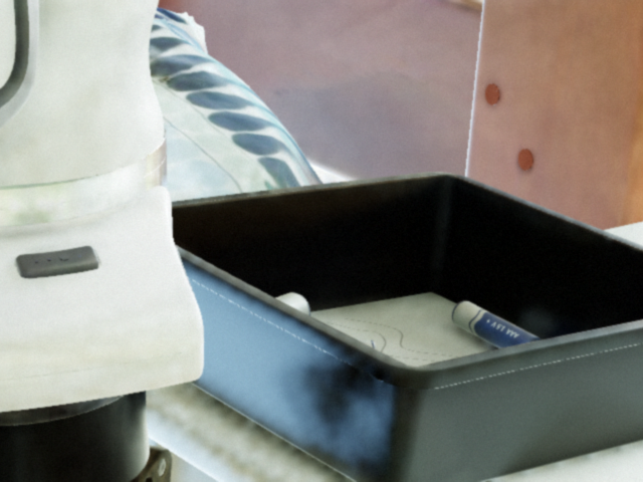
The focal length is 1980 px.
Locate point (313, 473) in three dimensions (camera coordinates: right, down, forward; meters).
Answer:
(-0.002, 0.075, 0.639)

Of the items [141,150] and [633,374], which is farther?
[633,374]

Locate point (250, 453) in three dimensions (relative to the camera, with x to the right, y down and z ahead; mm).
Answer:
(-23, 70, 655)

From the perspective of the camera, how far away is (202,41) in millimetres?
1099

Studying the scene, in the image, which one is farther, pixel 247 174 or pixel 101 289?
pixel 247 174

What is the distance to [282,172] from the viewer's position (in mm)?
922

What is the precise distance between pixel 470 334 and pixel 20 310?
28.9cm

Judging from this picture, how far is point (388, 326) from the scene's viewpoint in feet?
2.466

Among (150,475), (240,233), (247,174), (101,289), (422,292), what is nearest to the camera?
(101,289)

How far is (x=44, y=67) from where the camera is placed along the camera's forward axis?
1.670 ft

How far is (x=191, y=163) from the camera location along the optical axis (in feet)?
2.913

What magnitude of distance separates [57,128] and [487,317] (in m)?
0.267

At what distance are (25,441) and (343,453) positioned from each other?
4.58 inches

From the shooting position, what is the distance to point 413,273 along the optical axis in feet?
2.596

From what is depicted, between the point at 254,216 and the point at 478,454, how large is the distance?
158mm

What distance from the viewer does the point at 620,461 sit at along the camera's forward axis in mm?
663

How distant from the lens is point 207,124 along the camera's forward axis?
0.924m

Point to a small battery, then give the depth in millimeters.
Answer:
[475,324], 745 millimeters
